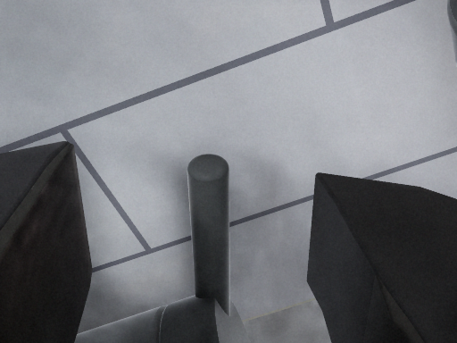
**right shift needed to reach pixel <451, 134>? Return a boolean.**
True

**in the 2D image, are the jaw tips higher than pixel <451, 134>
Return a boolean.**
False.

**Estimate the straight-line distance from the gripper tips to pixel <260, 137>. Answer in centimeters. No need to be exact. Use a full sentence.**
The gap between the jaw tips and pixel <260, 137> is about 2 centimeters.

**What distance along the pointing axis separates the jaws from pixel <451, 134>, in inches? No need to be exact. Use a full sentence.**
The forward offset of pixel <451, 134> from the gripper's fingertips along the approach axis is 1 inch.

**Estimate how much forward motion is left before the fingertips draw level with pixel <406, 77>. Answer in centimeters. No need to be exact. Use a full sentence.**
The forward distance from the fingertips along the approach axis to pixel <406, 77> is 2 centimeters.

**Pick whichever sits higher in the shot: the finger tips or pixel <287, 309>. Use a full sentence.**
In the shot, the finger tips appear higher than pixel <287, 309>.

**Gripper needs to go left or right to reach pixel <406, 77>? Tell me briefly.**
Relative to my fingers, pixel <406, 77> is on my right.

